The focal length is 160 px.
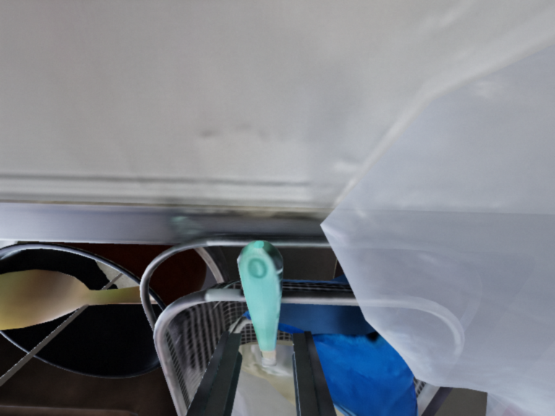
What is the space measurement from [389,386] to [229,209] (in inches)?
5.57

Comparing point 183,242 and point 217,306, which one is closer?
point 183,242

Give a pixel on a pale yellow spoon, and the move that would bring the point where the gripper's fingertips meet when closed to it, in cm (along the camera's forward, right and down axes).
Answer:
(32, 305), offset (9.2, -28.7, 2.8)

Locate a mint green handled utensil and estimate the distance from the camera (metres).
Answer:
(256, 269), 0.068 metres

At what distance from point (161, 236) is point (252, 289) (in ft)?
0.175

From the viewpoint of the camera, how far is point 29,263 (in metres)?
0.222

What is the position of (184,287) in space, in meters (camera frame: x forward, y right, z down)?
(0.243, -0.138, 0.118)

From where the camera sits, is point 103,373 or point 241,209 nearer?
point 241,209

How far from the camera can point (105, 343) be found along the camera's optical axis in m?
0.276

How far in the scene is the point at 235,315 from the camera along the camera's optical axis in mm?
177

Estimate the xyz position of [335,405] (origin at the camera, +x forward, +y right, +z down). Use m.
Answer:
(0.120, 0.043, 0.145)

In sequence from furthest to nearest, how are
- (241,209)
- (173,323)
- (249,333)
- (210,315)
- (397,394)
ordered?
(249,333) > (210,315) > (173,323) > (397,394) > (241,209)

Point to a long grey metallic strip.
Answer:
(161,224)

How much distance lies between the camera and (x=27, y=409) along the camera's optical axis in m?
0.263

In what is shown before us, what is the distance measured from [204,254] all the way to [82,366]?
0.843 ft

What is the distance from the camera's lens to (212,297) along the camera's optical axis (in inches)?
3.84

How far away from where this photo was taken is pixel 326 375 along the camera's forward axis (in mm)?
121

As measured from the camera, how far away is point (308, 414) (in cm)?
6.7

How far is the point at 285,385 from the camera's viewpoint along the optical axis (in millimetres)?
165

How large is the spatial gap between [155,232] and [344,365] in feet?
0.479
